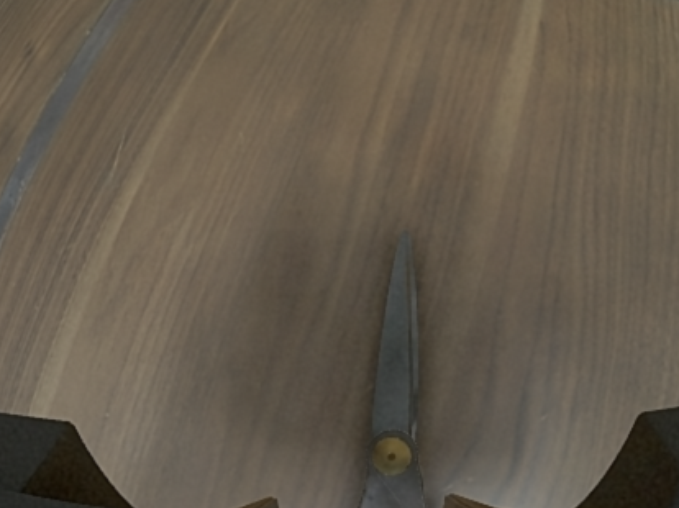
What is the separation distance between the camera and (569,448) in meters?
0.194

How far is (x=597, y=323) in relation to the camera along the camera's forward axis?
20.7 cm

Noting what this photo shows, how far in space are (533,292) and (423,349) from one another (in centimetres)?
5.3

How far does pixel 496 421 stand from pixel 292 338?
0.091m

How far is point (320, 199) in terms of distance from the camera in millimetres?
245

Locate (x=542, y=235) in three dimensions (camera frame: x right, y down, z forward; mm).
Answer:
(89, -8, 224)

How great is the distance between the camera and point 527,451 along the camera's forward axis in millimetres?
196

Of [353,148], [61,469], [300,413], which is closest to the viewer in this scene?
[61,469]

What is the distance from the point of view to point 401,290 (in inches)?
8.64

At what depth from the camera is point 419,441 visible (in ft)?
0.671

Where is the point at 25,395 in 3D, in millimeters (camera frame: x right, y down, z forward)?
(-161, 73, 236)

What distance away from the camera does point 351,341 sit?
22.2cm

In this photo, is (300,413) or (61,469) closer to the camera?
(61,469)

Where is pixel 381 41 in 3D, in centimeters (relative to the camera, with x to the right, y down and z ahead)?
(2.2, -11.3, 27.0)

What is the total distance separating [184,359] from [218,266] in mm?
45

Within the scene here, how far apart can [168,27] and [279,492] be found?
26.7cm

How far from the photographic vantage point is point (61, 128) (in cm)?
28.7

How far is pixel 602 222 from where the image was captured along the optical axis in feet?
0.725

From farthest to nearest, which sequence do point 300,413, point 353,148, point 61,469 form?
point 353,148
point 300,413
point 61,469

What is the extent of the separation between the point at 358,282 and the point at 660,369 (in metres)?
0.137

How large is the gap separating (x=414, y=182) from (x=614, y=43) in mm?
142
